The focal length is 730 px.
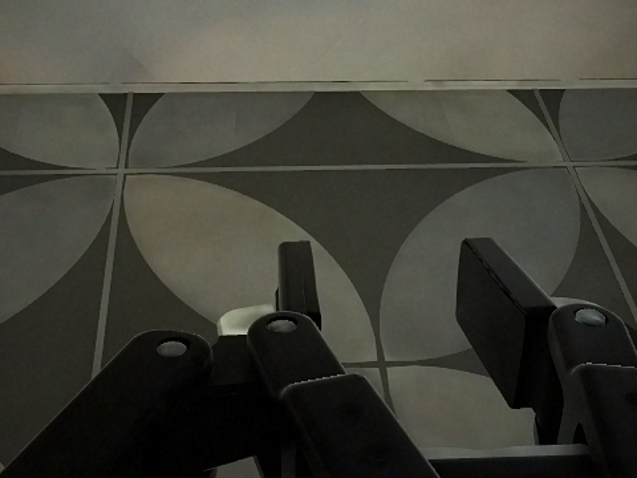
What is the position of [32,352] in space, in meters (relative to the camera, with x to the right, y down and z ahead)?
(-0.114, 0.045, 0.283)

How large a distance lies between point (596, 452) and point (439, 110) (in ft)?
1.056

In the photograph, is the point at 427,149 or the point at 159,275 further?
the point at 427,149

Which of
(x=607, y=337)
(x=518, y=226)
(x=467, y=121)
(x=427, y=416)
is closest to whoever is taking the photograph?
(x=607, y=337)

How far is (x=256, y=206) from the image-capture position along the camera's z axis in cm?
34.2

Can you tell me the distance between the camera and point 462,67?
1.323ft

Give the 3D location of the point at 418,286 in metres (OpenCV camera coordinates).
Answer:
(0.043, 0.020, 0.319)

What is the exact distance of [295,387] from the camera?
0.098 meters

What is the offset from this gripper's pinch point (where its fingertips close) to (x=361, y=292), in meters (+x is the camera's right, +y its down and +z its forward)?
(0.004, 0.015, 0.143)

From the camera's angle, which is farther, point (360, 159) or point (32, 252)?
point (360, 159)

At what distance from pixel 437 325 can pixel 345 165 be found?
101mm

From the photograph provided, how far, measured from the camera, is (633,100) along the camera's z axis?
41.4 cm

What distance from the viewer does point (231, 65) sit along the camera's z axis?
1.271 feet

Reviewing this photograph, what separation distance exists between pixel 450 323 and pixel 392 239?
0.163 feet

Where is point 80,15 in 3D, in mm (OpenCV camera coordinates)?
(-118, -111, 356)

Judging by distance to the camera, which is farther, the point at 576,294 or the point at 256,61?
the point at 256,61

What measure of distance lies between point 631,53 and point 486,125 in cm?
9.3

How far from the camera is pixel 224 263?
1.046 feet

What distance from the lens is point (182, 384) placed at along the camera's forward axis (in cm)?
10.8

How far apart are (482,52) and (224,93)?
0.463 ft

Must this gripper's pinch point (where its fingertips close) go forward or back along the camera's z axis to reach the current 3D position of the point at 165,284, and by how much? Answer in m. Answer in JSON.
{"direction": "forward", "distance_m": 0.138}

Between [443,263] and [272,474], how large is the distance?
21.8cm

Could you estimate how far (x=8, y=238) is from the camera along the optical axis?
12.56 inches

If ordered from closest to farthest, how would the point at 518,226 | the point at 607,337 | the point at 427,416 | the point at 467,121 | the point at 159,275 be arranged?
1. the point at 607,337
2. the point at 427,416
3. the point at 159,275
4. the point at 518,226
5. the point at 467,121

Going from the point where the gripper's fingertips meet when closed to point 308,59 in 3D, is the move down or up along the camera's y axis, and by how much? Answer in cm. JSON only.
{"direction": "up", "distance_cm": 10.4}

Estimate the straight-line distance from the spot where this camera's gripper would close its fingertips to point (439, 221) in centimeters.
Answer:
18.0

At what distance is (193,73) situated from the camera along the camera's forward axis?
38.9 cm
